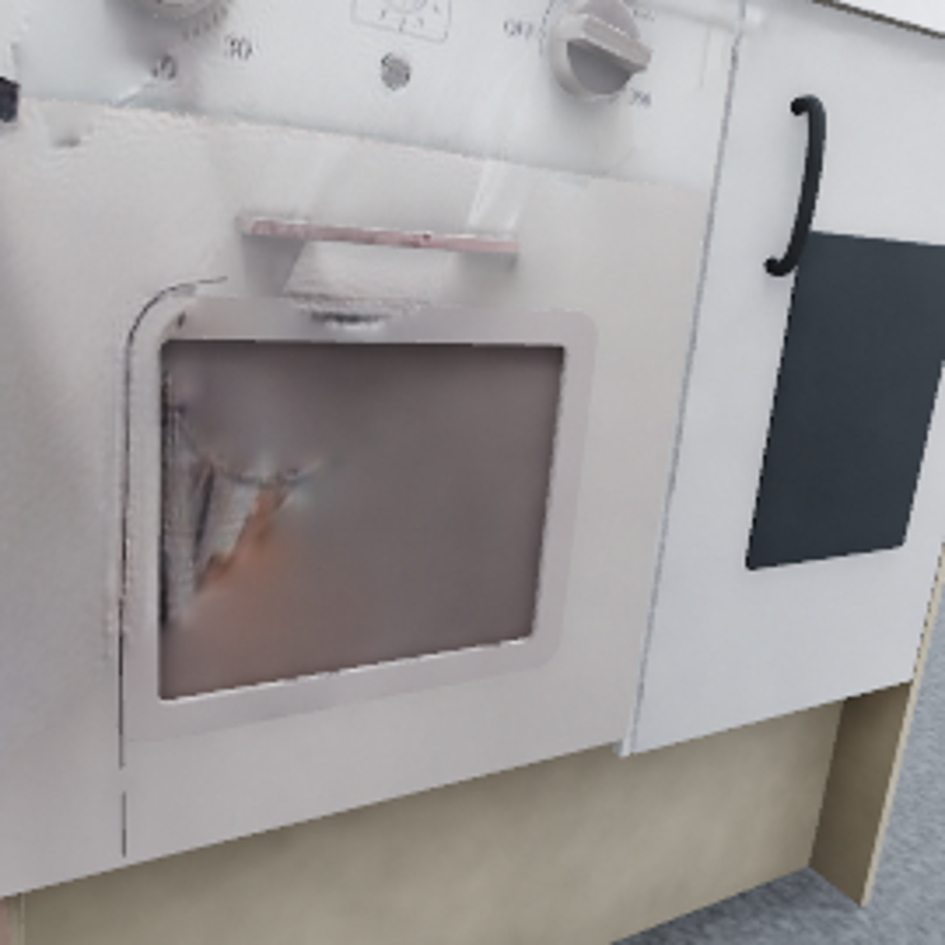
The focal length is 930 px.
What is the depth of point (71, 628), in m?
0.36
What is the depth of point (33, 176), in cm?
31.7
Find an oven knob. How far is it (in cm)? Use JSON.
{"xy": [586, 36], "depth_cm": 38.5}
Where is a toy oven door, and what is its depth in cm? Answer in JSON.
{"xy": [243, 484], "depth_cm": 38.6}
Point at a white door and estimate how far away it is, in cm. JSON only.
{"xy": [904, 271], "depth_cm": 55.6}
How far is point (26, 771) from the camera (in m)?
0.37
